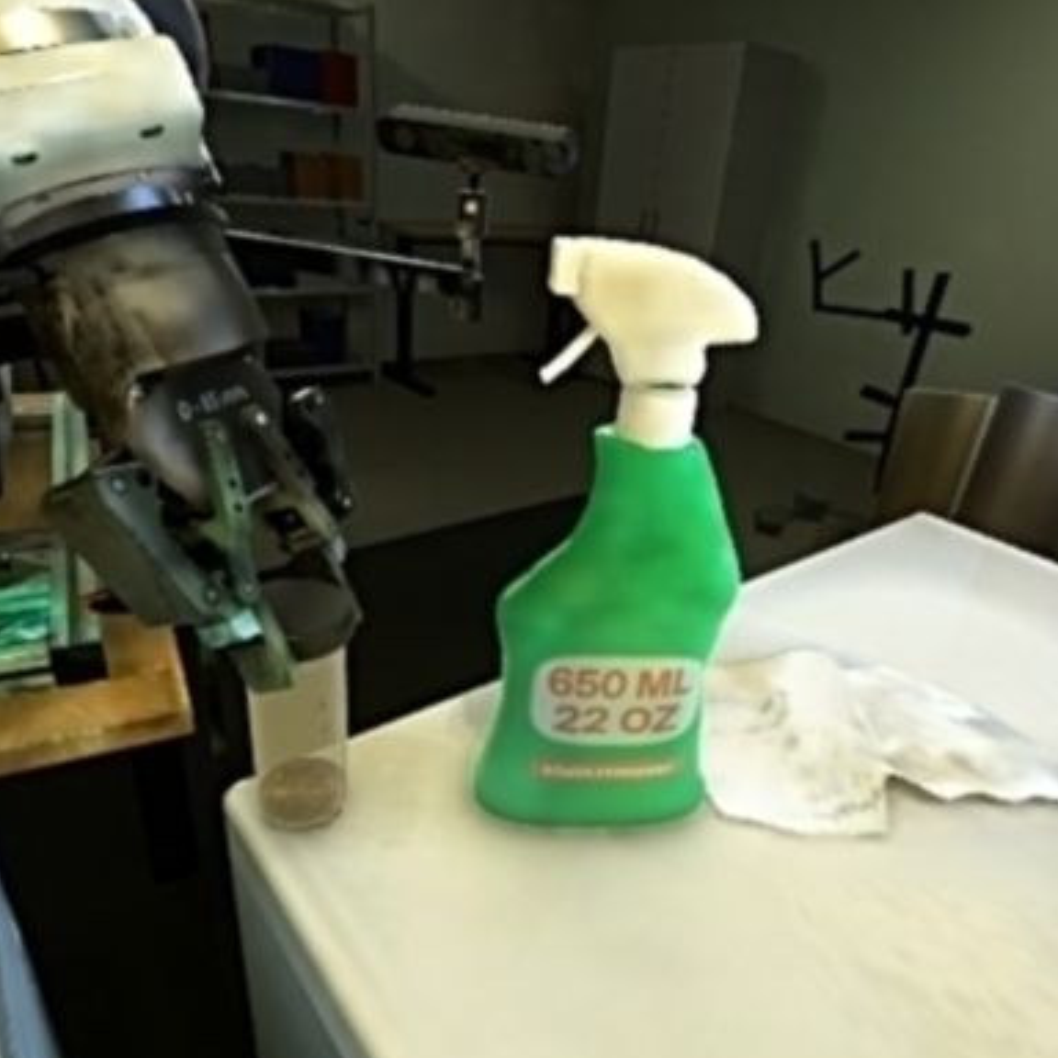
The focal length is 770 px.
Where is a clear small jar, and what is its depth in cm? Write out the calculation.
Position in the image: (285, 772)
Endpoints: (253, 742), (346, 735)
Apparent span = √((346 - 253)² + (742 - 735)²) = 93 px
Physical span ≈ 3.9 cm
Distance from the camera = focal length · physical span / apparent span = 770 · 3.9 / 93 = 32.3 cm
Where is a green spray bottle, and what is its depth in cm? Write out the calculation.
Position in the image: (610, 717)
Endpoints: (496, 613), (715, 646)
Apparent span = √((715 - 496)² + (646 - 613)²) = 221 px
Physical span ≈ 10.1 cm
Distance from the camera = focal length · physical span / apparent span = 770 · 10.1 / 221 = 35.2 cm
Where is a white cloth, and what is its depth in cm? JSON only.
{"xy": [761, 728], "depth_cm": 45.2}
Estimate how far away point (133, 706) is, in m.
0.655
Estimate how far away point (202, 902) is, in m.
1.375
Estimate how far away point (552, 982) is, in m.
0.309
